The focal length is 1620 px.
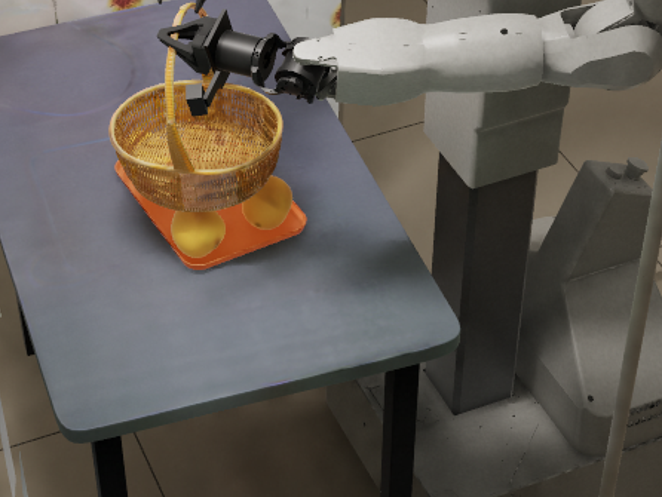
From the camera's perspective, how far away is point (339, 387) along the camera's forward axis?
3092 mm

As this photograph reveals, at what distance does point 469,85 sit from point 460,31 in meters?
0.07

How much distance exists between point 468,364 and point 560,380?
0.16 meters

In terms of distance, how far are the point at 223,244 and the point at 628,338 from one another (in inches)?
24.35

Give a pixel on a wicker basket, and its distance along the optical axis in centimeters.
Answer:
(217, 180), 244.4 centimeters

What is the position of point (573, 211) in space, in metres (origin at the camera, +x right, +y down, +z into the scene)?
(0.411, -0.064, 2.823)

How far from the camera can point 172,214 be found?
255.4 centimetres

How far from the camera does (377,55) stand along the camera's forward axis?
7.120 ft

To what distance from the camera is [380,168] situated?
380.8cm

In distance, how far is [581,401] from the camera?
9.203 feet

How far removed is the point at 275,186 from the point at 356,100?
310mm

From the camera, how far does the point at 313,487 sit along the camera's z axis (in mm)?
3110

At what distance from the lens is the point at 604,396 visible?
2.81 metres

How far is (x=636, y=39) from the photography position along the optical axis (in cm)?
218.7

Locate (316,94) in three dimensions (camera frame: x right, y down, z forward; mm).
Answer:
(-19, -213, 2240)
